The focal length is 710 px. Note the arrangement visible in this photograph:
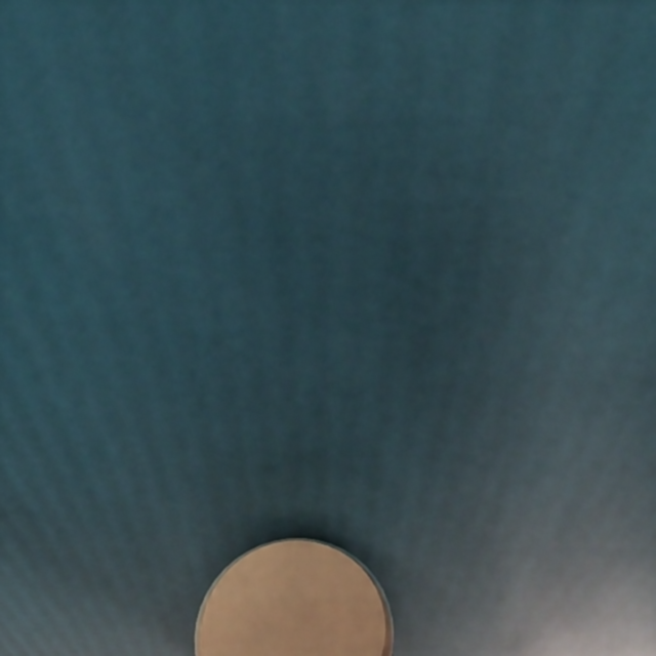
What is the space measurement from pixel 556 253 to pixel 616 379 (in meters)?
0.014

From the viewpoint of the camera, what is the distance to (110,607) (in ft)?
0.274

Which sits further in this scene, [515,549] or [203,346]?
[515,549]

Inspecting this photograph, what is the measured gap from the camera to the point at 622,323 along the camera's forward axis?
0.155ft

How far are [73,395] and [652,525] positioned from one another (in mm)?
53

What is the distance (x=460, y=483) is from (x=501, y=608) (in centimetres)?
2.8

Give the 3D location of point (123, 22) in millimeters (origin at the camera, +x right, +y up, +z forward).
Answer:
(-10, 14, 33)

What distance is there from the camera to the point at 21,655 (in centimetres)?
9.6

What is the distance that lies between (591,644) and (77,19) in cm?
9.0

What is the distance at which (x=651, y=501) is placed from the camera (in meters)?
0.064

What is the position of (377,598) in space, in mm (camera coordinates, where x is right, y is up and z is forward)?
(4, -24, 62)

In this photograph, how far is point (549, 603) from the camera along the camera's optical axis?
3.17 inches

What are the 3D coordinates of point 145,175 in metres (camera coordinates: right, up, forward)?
(-0.010, 0.008, 0.039)

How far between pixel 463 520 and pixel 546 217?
0.117 feet

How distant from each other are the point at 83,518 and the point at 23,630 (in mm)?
33

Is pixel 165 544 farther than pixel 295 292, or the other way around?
pixel 165 544

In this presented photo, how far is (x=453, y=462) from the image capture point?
60 mm

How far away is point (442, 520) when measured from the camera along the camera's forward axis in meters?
0.067

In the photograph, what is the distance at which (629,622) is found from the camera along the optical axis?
84mm

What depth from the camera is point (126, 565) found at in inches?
2.97
